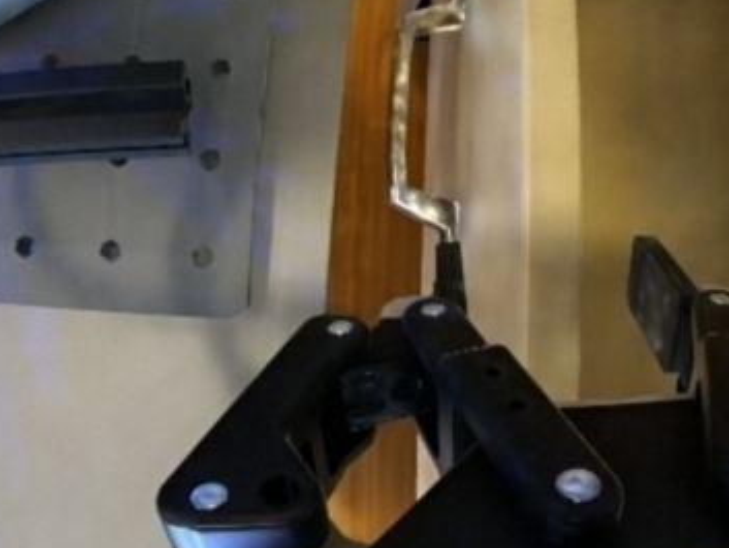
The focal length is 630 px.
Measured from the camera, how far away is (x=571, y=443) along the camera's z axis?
7.8cm

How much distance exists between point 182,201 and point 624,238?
0.200m

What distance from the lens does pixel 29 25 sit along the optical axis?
15.6 centimetres

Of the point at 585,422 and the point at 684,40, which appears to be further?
the point at 684,40

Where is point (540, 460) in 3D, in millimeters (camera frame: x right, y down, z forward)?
(22, 24, 76)

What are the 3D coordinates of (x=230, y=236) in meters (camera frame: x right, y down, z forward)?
(-0.035, -0.009, 0.162)

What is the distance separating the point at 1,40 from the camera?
0.155m

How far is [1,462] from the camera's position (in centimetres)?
16.4

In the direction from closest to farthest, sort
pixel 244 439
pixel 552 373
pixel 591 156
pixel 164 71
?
1. pixel 244 439
2. pixel 164 71
3. pixel 552 373
4. pixel 591 156

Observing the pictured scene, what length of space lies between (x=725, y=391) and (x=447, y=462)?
50 mm

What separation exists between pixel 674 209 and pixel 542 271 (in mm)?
151

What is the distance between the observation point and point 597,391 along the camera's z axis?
0.872ft

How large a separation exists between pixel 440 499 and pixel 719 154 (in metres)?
0.278

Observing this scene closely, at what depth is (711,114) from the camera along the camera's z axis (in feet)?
0.923

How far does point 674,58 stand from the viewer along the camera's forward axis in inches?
11.01

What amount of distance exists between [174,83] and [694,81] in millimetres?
262

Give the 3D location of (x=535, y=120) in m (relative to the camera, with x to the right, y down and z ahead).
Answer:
(0.048, -0.043, 0.168)

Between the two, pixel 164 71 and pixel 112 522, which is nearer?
pixel 164 71

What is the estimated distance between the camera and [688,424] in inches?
3.46

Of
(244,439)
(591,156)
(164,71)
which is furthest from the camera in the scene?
(591,156)

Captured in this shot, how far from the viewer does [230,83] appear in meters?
0.163

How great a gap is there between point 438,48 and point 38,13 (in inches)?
7.04

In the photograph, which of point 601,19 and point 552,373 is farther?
point 601,19
